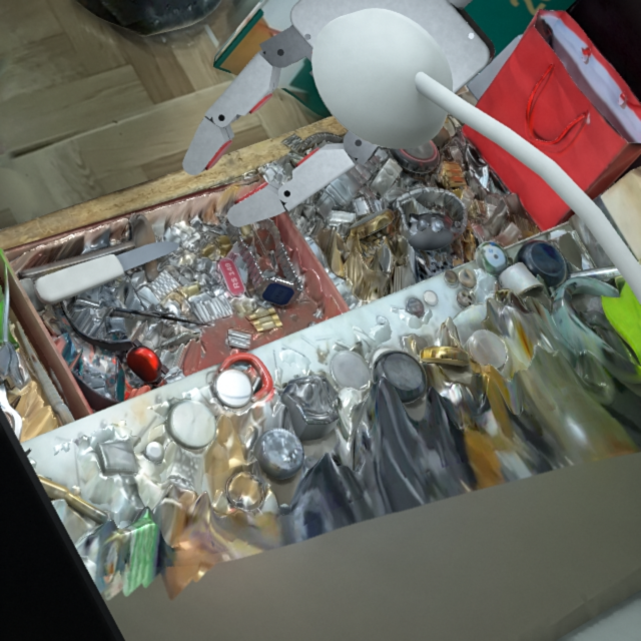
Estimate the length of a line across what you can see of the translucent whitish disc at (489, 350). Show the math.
Real size ≈ 4.1 cm
Endpoints: (469, 336), (504, 361)
Apparent size = √((504 - 469)² + (361 - 336)²) = 43 px
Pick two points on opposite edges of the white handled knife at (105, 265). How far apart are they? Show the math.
Real size ≈ 2.4 cm
Endpoints: (102, 256), (111, 281)
Apparent size = √((111 - 102)² + (281 - 256)²) = 27 px
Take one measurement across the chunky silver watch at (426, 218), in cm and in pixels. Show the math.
Real size ≈ 7.5 cm
Endpoints: (395, 229), (465, 205)
Apparent size = √((465 - 395)² + (229 - 205)²) = 74 px
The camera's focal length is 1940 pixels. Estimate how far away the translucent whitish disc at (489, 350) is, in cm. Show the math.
Depth = focal length · real size / apparent size = 1940 · 4.1 / 43 = 185.0 cm
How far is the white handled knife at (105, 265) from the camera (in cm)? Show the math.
Depth = focal length · real size / apparent size = 1940 · 2.4 / 27 = 172.4 cm
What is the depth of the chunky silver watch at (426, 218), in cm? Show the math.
Depth = focal length · real size / apparent size = 1940 · 7.5 / 74 = 196.6 cm
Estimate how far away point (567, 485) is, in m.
1.782
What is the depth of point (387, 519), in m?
1.681
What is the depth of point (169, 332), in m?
1.757
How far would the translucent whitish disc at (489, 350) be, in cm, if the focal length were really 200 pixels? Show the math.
Depth = focal length · real size / apparent size = 200 · 4.1 / 43 = 19.1 cm
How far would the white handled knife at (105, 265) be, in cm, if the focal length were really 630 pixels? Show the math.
Depth = focal length · real size / apparent size = 630 · 2.4 / 27 = 56.0 cm
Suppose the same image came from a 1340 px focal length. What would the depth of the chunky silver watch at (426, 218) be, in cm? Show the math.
Depth = focal length · real size / apparent size = 1340 · 7.5 / 74 = 135.8 cm
